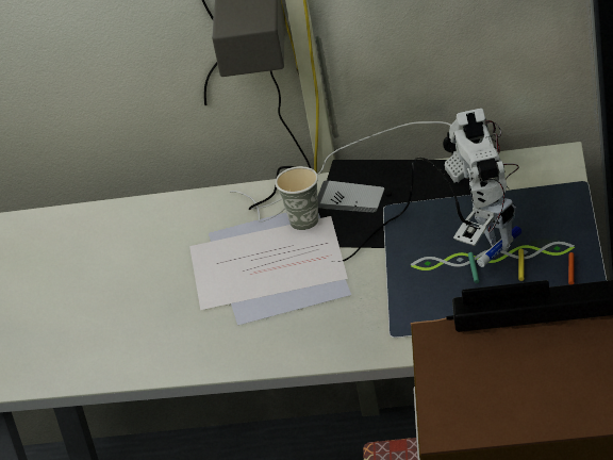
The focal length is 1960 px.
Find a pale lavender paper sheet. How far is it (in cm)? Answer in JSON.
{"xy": [298, 299], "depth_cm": 360.5}
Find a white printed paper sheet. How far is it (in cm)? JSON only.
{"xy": [298, 257], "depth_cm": 370.1}
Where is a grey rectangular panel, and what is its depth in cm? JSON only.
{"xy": [365, 202], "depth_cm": 379.3}
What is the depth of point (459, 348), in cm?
313.6
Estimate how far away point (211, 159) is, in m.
4.00
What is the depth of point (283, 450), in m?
4.36
